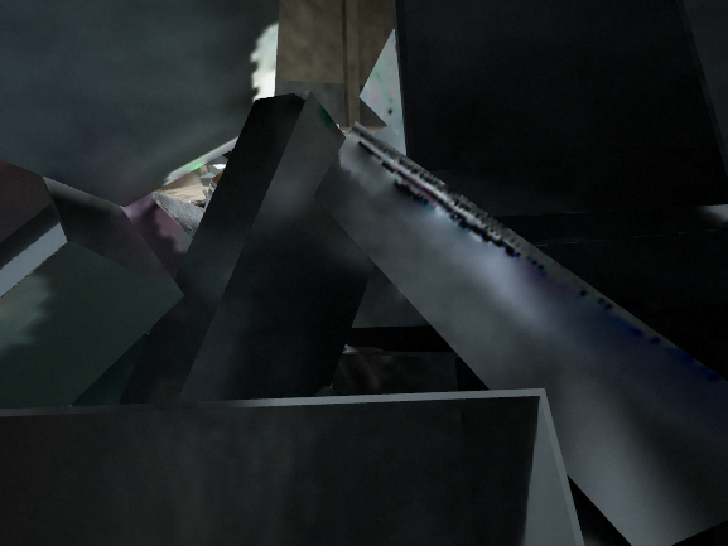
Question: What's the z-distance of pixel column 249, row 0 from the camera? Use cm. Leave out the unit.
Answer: 12.0

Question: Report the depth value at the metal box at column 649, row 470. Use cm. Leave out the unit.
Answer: 7.4

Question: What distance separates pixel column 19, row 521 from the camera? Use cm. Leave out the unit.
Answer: 7.8

